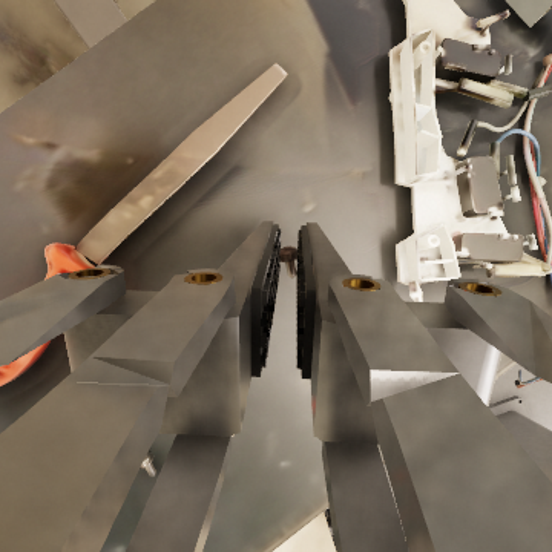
1. Need the left-right offset of the door switch assembly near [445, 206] wrt the fingertips. Round it.
3 inches right
2. Approach-axis distance from fingertips to the door switch assembly, please. Round it.
about 2 inches
3. Work out whether, in its camera frame, the gripper shifts up or down to point straight at the door switch assembly.
up
